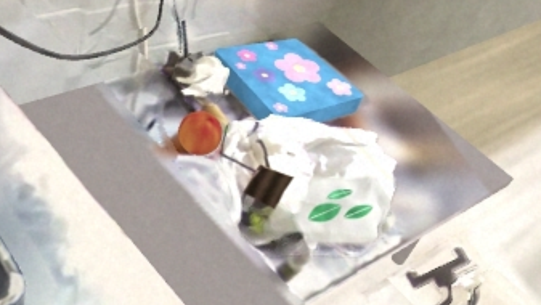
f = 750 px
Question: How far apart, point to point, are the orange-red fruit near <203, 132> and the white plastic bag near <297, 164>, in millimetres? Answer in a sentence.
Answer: From the orange-red fruit near <203, 132> to the white plastic bag near <297, 164> it is 145 mm.

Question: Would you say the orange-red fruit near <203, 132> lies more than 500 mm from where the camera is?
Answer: yes

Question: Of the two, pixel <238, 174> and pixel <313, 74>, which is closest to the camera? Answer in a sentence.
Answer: Between pixel <238, 174> and pixel <313, 74>, the one that comes first in depth is pixel <238, 174>.

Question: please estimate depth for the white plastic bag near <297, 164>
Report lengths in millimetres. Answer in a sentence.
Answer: From the viewpoint of this photo, the white plastic bag near <297, 164> is 1069 mm away.

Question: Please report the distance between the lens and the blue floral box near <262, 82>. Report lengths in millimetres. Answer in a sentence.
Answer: From the viewpoint of this photo, the blue floral box near <262, 82> is 1261 mm away.

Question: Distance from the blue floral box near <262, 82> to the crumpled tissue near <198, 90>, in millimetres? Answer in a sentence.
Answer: Taking depth into account, the crumpled tissue near <198, 90> and the blue floral box near <262, 82> are 124 mm apart.

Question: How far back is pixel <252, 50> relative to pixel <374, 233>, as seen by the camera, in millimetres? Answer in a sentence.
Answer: From the camera, pixel <252, 50> is more distant than pixel <374, 233> by 279 mm.

